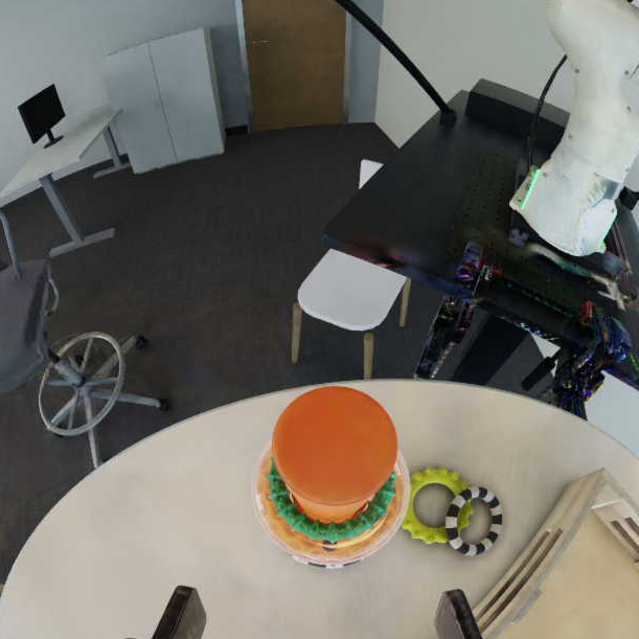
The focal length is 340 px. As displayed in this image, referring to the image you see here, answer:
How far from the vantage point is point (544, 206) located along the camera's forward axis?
41.5 cm

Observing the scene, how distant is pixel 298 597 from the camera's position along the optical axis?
20.6 cm

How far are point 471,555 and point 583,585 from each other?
0.133m

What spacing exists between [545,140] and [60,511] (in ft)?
4.350

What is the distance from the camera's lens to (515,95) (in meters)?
0.871

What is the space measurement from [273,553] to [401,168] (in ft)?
2.137

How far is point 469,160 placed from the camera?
26.09 inches

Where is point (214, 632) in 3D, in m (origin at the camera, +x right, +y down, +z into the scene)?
(-0.089, 0.250, 0.183)

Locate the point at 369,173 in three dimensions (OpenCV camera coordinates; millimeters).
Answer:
(173, -518, 1120)

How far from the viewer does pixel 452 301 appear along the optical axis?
0.429 metres

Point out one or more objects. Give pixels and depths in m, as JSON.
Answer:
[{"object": "yellow green ring", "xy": [430, 473], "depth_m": 0.255}, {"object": "white chair", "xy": [365, 286], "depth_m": 1.224}, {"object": "ring holder", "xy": [332, 478], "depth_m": 0.092}, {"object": "striped ring", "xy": [497, 516], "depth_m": 0.229}]

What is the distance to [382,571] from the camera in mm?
217

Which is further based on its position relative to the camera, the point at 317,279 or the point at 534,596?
the point at 317,279

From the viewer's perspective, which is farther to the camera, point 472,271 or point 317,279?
point 317,279

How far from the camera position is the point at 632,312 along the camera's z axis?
1.337 feet

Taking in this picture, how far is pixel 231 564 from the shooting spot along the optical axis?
0.222m

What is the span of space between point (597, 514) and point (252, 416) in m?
0.362

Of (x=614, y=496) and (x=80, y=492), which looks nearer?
(x=614, y=496)
